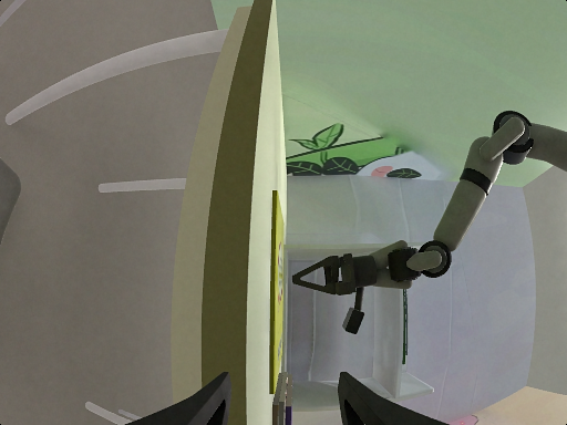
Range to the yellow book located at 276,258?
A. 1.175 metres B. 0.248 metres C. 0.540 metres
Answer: B
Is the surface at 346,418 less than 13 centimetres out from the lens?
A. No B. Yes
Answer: B
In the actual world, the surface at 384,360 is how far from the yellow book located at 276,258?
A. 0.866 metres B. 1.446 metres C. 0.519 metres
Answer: C
